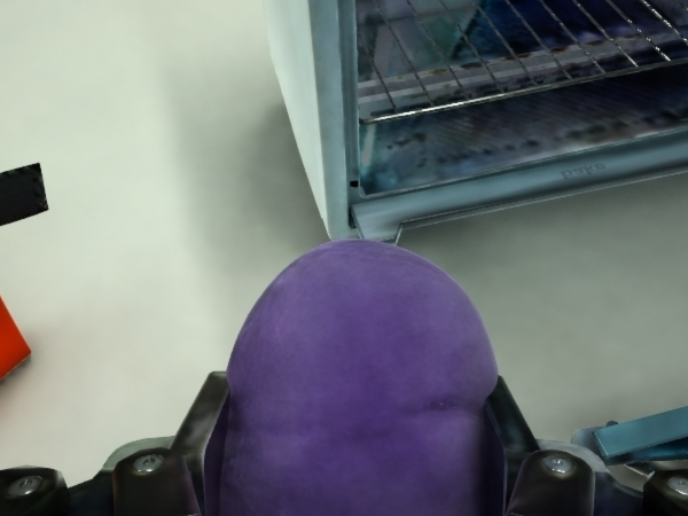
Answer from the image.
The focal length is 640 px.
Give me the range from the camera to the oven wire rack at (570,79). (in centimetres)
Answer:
It's roughly 31.2 centimeters from the lens.
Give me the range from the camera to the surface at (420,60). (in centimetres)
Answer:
It's roughly 40.2 centimeters from the lens.
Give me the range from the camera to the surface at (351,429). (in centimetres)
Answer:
It's roughly 12.1 centimeters from the lens.
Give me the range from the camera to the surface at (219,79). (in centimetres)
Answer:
It's roughly 48.0 centimeters from the lens.
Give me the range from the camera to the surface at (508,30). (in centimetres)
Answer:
It's roughly 42.0 centimeters from the lens.
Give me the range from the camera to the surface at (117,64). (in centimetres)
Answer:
It's roughly 49.8 centimeters from the lens.
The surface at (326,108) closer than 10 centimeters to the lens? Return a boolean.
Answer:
False
